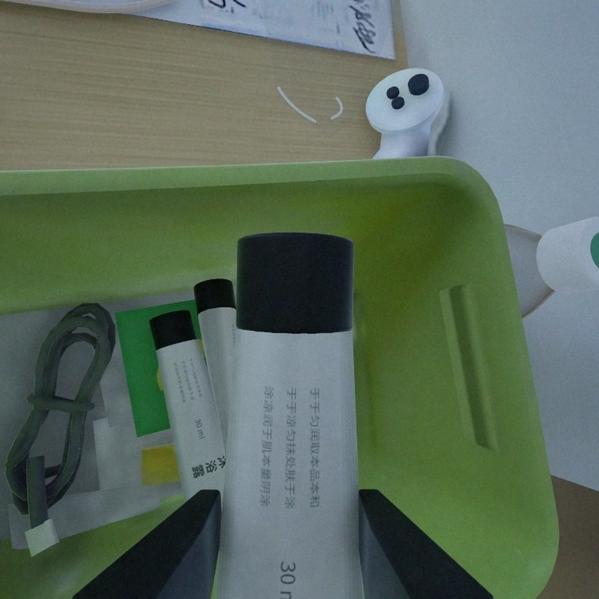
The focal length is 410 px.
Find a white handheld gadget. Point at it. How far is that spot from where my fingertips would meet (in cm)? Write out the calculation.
Where the fingertips would meet: at (278, 512), depth ≈ 8.8 cm
White handheld gadget: at (416, 93), depth ≈ 31.5 cm
Ahead = object depth − fingertip depth = 31.5 − 8.8 = 22.7 cm
Right of the fingertips ≈ 9.3 cm
Down from the fingertips ≈ -20.2 cm
Total distance = √(ahead² + right² + down²) = √(22.7² + 9.3² + (-20.2)²) = 31.8 cm
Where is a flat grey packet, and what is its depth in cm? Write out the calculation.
Pixel: (65, 519)
Edge pixels: (99, 490), (109, 523)
Apparent span = √((109 − 99)² + (523 − 490)²) = 34 px
Physical span ≈ 2.0 cm
Distance = focal length × physical span / apparent span = 410 × 2.0 / 34 = 24.1 cm
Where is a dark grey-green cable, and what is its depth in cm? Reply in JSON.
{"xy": [30, 477], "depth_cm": 21.5}
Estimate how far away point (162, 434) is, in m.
0.259
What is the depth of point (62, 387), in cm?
24.5
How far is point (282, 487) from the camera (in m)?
0.077
